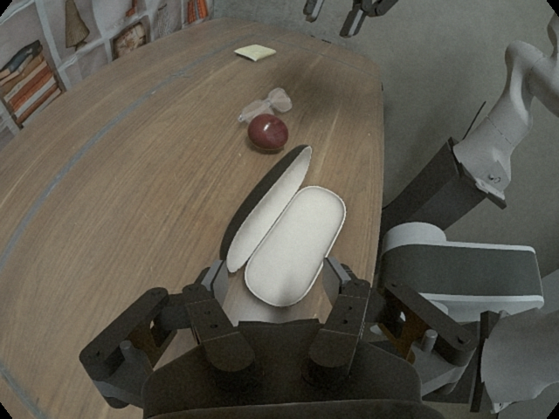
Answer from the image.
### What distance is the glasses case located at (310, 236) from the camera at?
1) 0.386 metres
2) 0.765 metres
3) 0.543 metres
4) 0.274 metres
4) 0.274 metres

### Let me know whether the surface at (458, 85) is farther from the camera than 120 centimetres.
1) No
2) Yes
1) No

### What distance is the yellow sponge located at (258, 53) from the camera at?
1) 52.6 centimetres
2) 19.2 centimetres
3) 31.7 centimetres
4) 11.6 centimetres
1) 52.6 centimetres

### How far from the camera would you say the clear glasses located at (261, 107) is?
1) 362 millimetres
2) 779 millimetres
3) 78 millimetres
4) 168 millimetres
1) 362 millimetres

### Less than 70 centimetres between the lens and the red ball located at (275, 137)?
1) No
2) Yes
2) Yes

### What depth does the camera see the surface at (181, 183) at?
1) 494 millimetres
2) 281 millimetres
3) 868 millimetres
2) 281 millimetres

